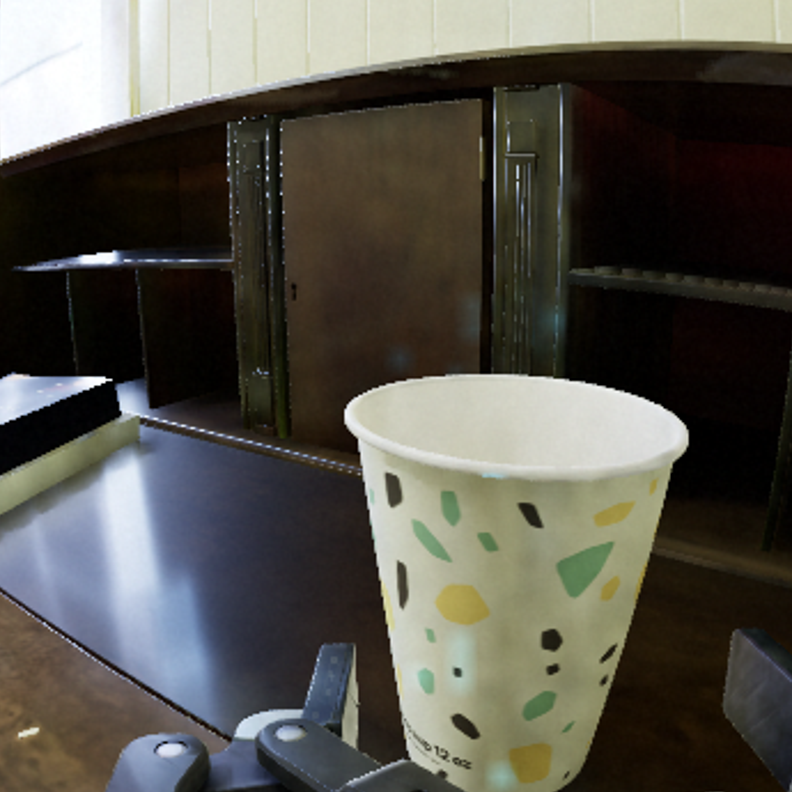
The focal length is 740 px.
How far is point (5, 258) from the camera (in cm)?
69.2
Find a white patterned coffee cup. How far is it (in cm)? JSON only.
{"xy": [556, 554], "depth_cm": 16.0}
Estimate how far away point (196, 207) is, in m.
0.85
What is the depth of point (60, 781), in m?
0.22
